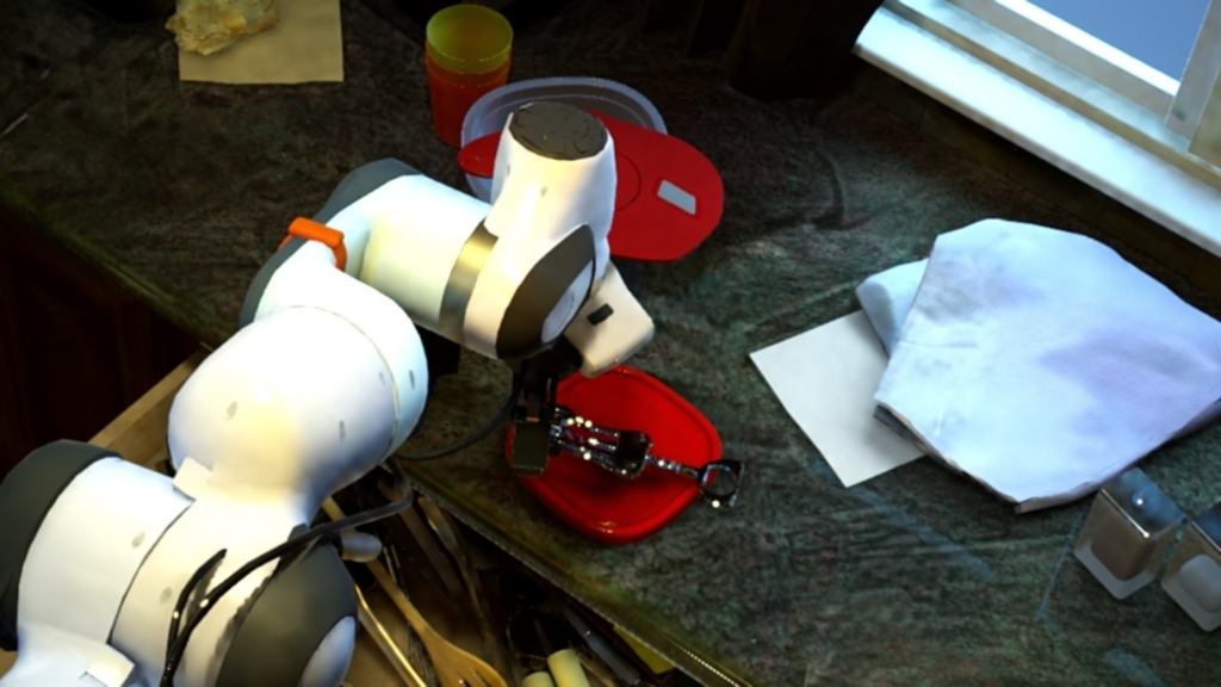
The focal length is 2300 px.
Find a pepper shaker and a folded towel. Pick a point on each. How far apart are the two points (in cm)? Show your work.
Pepper shaker: at (1141, 523), depth ~ 183.2 cm
Folded towel: at (1095, 388), depth ~ 200.4 cm
Offset in the image plane ~ 10.4 cm
Depth offset = 200.4 - 183.2 = 17.2 cm
Straight-line distance = sqrt(offset in the image plane**2 + depth offset**2) = sqrt(10.4**2 + 17.2**2) = 20.1 cm
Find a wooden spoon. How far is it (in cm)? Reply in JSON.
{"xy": [451, 675], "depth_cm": 195.1}
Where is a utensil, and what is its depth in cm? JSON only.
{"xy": [521, 589], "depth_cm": 202.9}
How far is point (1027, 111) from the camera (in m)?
2.142
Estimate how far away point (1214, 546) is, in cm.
182.4
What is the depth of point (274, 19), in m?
2.238
